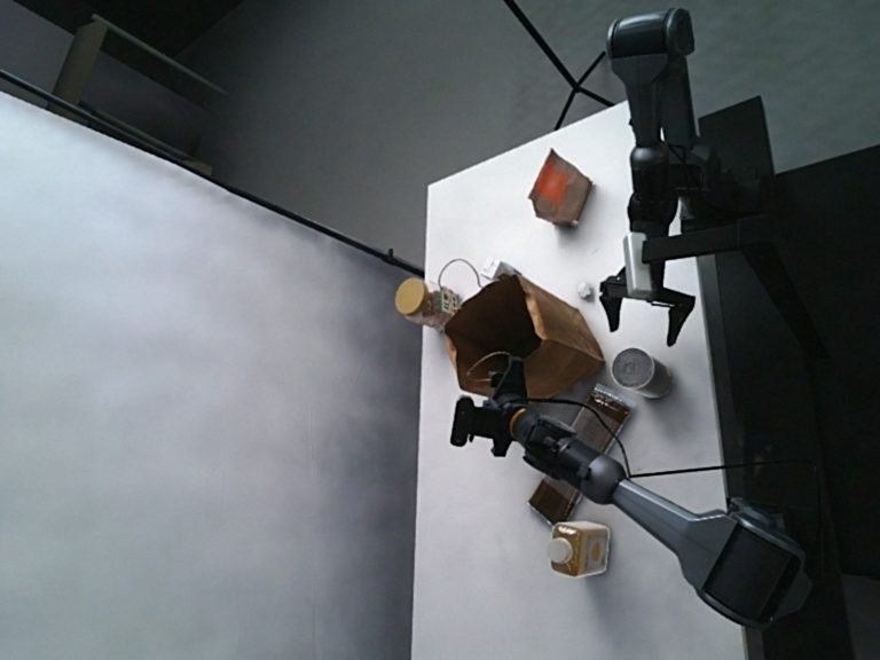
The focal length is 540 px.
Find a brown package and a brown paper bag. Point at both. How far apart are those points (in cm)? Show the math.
Brown package: at (547, 196), depth ≈ 118.3 cm
Brown paper bag: at (488, 345), depth ≈ 123.4 cm
Difference across the image ≈ 34.8 cm
Depth difference = 123.4 − 118.3 = 5.1 cm
Straight-line distance = √(difference across the image² + depth difference²) = √(34.8² + 5.1²) = 35.2 cm
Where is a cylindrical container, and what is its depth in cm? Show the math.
Pixel: (639, 377)
Edges: (633, 390), (651, 355)
Apparent span = √((651 − 633)² + (390 − 355)²) = 39 px
Real span ≈ 6.8 cm
Depth = focal length × real span / apparent span = 540 × 6.8 / 39 = 94.2 cm
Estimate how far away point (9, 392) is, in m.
0.978
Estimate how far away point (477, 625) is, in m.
1.170
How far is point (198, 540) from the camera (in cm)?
117.8
